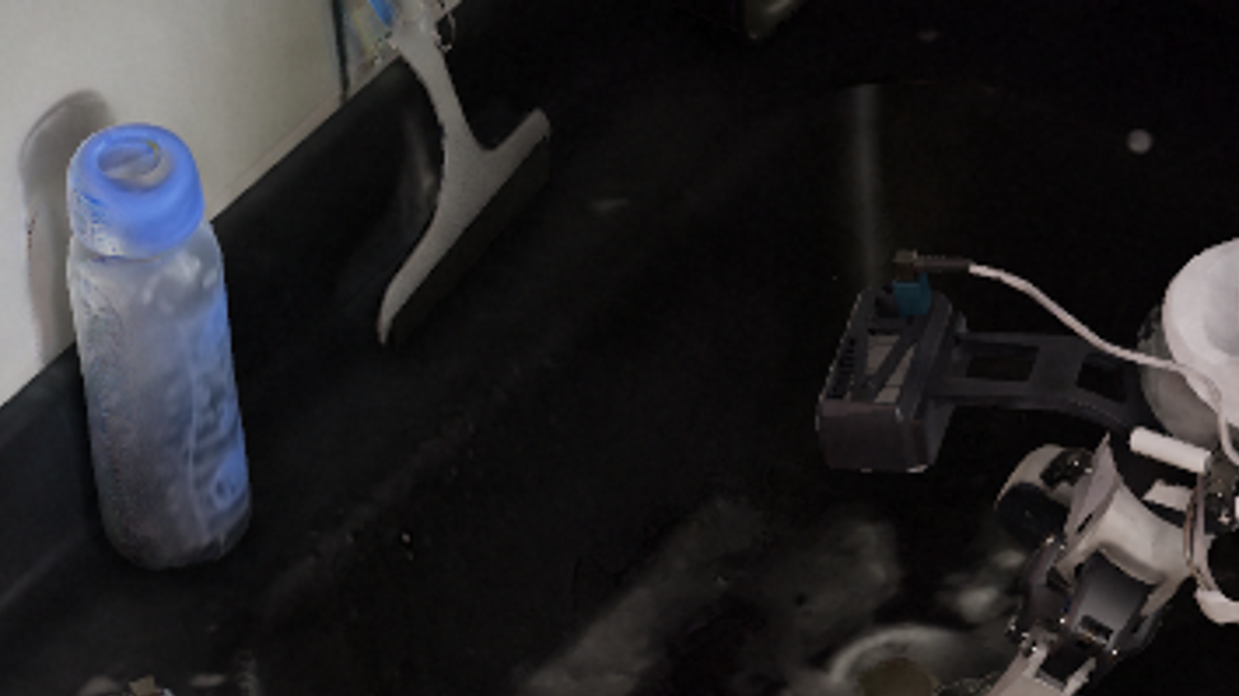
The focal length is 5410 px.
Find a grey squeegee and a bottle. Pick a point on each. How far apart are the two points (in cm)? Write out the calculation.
Grey squeegee: pixel (491, 204), depth ≈ 204.4 cm
Bottle: pixel (169, 382), depth ≈ 186.3 cm
Gap in the image plane ≈ 12.5 cm
Depth gap = 204.4 - 186.3 = 18.1 cm
Total distance = √(gap in the image plane² + depth gap²) = √(12.5² + 18.1²) = 22.0 cm
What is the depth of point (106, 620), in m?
1.91
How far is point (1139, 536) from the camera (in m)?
1.83
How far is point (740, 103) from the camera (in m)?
2.11
